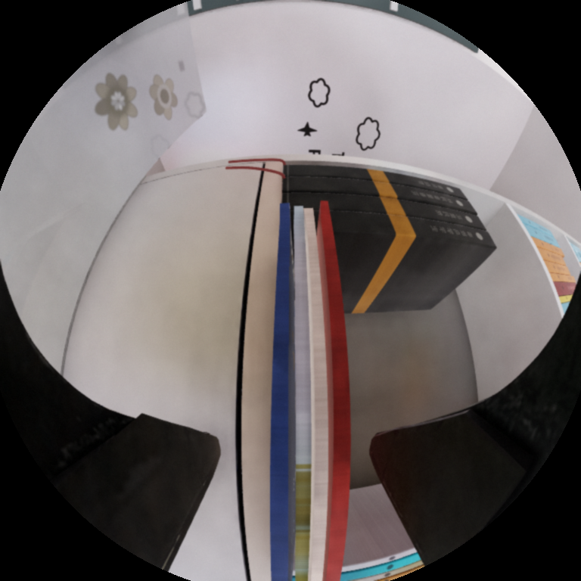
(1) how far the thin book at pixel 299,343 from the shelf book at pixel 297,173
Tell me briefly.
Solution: Roughly 171 mm.
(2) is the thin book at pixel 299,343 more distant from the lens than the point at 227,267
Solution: No
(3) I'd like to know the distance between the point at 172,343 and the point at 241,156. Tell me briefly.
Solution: That's roughly 1463 mm.
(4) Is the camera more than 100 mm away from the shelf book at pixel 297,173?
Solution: Yes
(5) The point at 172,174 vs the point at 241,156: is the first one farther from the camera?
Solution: No
